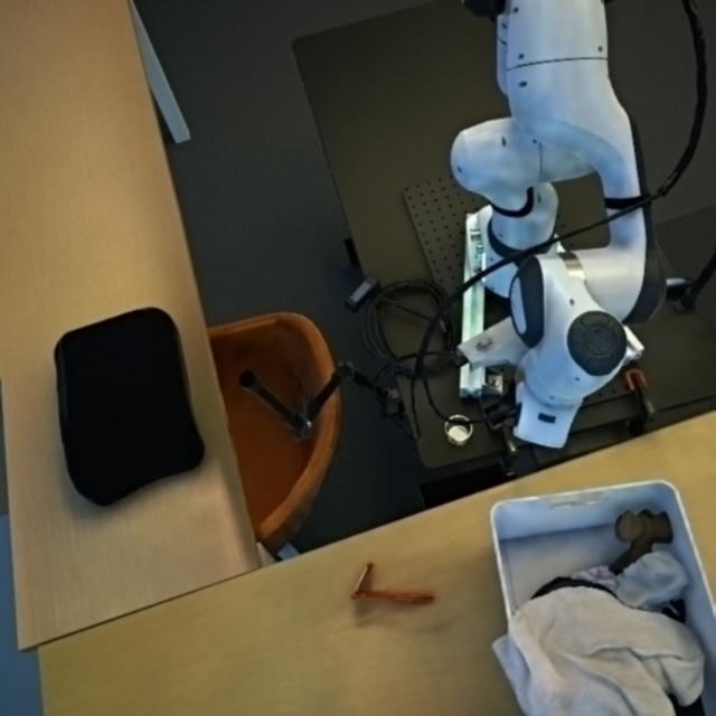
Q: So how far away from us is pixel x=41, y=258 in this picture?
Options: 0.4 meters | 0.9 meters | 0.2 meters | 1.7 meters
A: 1.7 meters
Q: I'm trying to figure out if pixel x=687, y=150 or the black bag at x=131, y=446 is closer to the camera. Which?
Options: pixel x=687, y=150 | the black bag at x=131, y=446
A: pixel x=687, y=150
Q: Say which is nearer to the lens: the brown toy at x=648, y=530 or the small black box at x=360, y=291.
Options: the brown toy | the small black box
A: the brown toy
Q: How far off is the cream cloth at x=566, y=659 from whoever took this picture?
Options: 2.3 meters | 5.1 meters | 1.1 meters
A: 1.1 meters
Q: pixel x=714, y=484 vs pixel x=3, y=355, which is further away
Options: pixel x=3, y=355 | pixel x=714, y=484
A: pixel x=3, y=355
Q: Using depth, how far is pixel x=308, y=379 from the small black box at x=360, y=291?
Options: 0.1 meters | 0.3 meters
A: 0.3 meters
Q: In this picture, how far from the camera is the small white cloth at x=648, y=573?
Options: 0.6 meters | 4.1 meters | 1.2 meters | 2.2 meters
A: 1.2 meters
